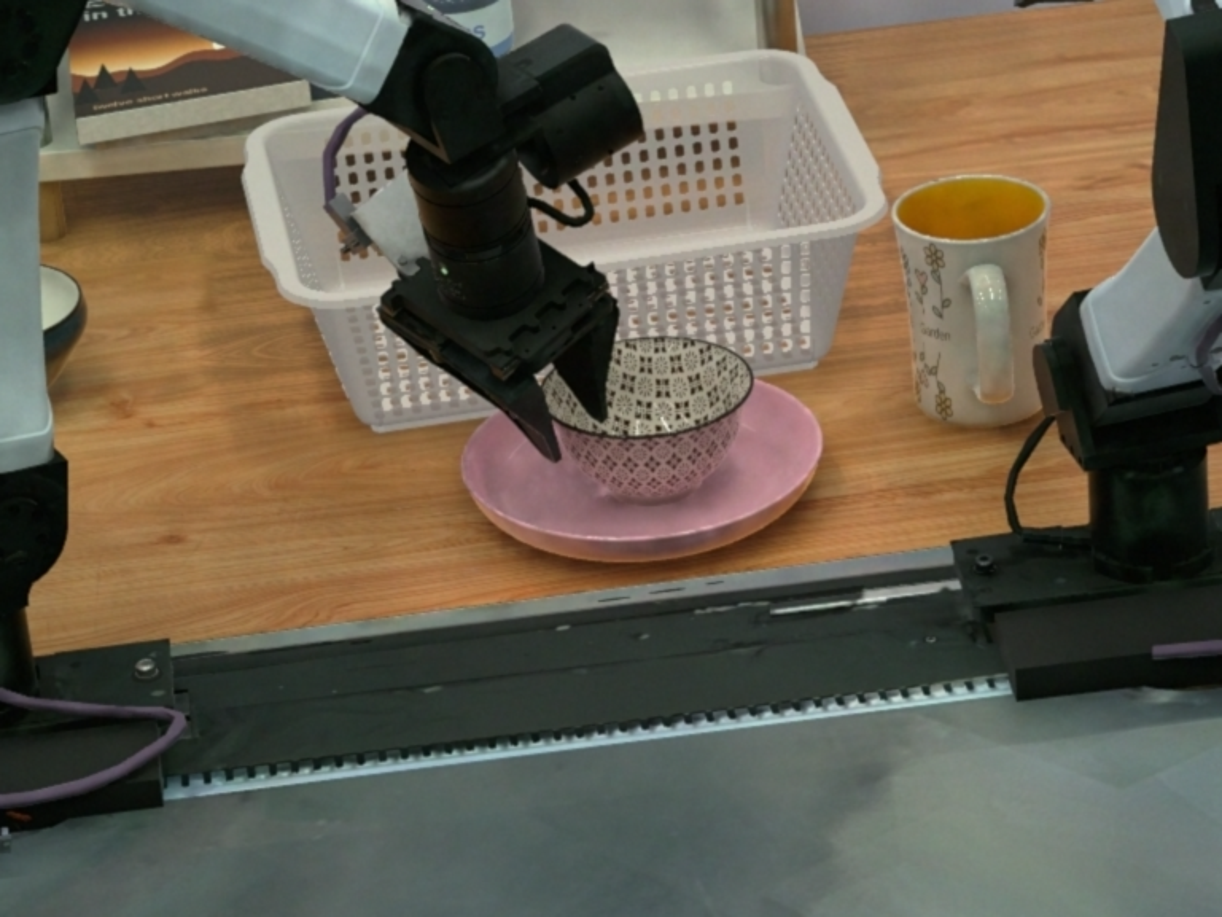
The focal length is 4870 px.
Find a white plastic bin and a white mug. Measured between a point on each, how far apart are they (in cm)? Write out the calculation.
White plastic bin: pixel (774, 75), depth ≈ 293.5 cm
White mug: pixel (952, 273), depth ≈ 267.1 cm
Difference across the image ≈ 15.7 cm
Depth difference = 293.5 - 267.1 = 26.4 cm
Total distance = √(difference across the image² + depth difference²) = √(15.7² + 26.4²) = 30.7 cm
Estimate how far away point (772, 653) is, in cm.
250.2
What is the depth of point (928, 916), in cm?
228.4
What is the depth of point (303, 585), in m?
2.624
